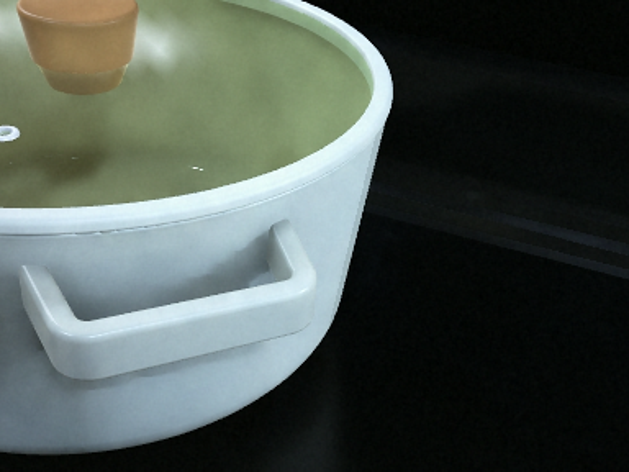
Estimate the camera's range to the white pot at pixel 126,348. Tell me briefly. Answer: The depth of the white pot at pixel 126,348 is 22.7cm.
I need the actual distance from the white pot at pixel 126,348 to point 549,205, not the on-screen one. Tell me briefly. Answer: distance from the white pot at pixel 126,348 to point 549,205 is roughly 31.8cm
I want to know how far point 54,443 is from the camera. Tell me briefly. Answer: Point 54,443 has a depth from the camera of 29.6cm.
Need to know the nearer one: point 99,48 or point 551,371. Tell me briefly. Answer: Point 99,48 and point 551,371 differ in depth, and the closer of them is point 99,48.
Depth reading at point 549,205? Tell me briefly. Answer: Relative to the camera, point 549,205 sits at a depth of 48.1cm.
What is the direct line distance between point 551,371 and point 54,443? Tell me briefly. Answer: Taking depth into account, point 551,371 and point 54,443 are 21.9cm apart.
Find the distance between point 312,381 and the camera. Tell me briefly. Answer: Measured from the camera, point 312,381 is 37.2cm away.
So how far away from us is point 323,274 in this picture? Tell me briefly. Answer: Relative to the camera, point 323,274 sits at a depth of 31.8cm.
